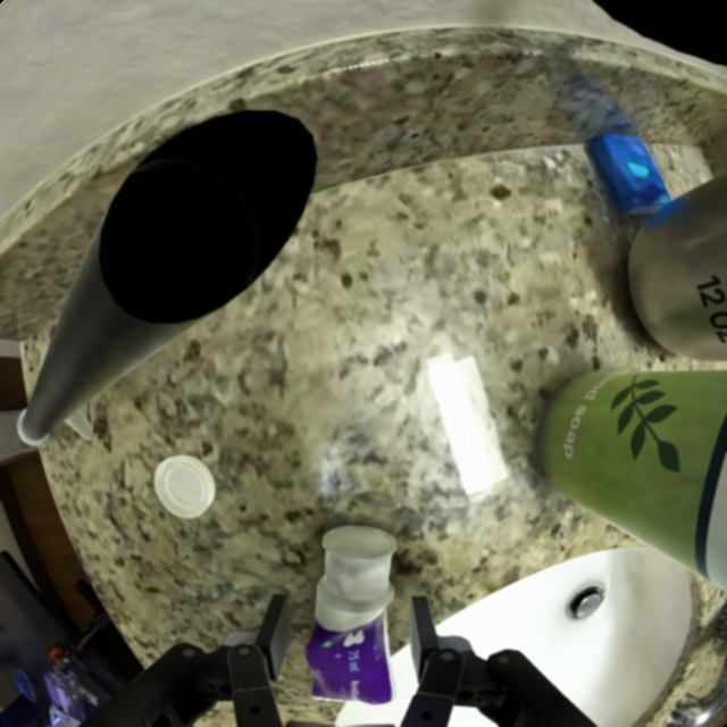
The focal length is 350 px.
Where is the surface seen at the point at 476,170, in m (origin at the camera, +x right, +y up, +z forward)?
(0.059, 0.101, 0.159)

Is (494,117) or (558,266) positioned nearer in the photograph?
(494,117)

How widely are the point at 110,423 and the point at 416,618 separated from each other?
177 millimetres

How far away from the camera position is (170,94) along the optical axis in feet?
0.271

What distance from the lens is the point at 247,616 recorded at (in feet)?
0.498

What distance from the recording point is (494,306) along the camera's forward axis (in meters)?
0.156

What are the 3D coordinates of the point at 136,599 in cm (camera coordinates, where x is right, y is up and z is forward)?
(-14.1, -14.6, 15.2)

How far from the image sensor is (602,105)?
116 millimetres

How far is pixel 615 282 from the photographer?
15.7 cm

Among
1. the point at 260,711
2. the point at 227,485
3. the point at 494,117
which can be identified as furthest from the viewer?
the point at 227,485

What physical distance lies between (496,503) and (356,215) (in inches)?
6.09

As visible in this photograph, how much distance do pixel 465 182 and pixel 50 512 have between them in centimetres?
175.3

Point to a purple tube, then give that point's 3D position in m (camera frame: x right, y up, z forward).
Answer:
[348, 645], at (-0.007, -0.128, 0.124)

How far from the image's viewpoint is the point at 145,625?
15.1 cm

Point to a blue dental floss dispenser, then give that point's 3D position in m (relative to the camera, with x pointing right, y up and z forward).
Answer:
(624, 182), at (0.146, 0.101, 0.141)

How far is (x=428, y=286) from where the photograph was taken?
15.7 cm

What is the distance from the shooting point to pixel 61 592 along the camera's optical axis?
3.153 ft

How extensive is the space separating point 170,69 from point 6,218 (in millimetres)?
94

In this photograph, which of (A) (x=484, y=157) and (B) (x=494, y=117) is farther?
(A) (x=484, y=157)
